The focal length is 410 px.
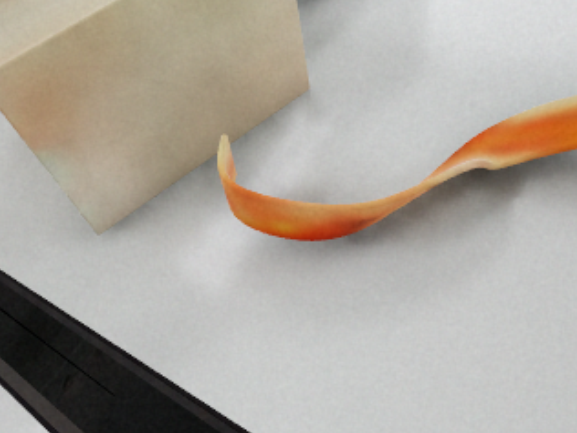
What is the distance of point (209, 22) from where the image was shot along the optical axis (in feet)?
0.392

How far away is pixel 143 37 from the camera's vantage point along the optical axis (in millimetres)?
107

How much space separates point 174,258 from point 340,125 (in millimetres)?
72

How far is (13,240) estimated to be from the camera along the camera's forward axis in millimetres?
134

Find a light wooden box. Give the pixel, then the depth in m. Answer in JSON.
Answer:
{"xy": [106, 90], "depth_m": 0.107}

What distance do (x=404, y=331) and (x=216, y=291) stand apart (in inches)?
1.78

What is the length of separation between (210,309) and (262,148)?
0.064 meters

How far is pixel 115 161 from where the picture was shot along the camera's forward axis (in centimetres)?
11.9

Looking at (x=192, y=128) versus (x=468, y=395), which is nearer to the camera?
(x=468, y=395)

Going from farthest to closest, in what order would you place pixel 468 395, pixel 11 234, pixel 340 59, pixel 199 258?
1. pixel 340 59
2. pixel 11 234
3. pixel 199 258
4. pixel 468 395

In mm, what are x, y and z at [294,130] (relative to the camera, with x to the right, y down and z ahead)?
(0, -30, 146)

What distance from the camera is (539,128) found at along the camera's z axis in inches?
4.45

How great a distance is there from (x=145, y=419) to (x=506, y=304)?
90.6cm

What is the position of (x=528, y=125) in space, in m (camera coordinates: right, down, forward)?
(0.057, -0.023, 0.116)

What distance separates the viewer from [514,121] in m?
0.120

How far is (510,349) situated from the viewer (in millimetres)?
87

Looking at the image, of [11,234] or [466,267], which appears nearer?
[466,267]

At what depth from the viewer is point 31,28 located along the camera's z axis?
0.101 metres
